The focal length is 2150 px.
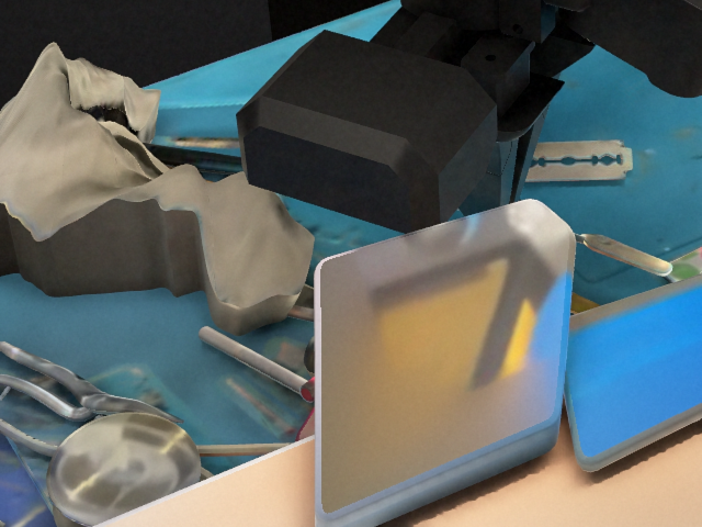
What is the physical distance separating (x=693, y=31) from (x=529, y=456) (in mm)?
161

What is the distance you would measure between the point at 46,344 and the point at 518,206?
23.3cm

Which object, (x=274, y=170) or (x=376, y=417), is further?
(x=274, y=170)

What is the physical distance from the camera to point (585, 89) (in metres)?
0.756

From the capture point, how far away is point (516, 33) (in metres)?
0.588

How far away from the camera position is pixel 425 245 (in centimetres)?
47.5

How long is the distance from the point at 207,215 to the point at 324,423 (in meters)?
0.228

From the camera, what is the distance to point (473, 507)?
44.2cm

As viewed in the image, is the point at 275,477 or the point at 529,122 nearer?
the point at 275,477

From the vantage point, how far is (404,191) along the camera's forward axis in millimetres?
553

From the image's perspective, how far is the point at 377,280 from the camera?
0.468 meters

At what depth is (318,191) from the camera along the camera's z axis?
570mm

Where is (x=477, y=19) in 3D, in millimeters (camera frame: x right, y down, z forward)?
(35, -68, 596)

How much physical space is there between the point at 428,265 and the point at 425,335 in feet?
0.064

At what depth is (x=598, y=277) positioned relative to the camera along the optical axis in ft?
2.219

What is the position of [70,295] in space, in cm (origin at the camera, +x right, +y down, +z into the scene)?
(-9.0, 1.0, 68.8)
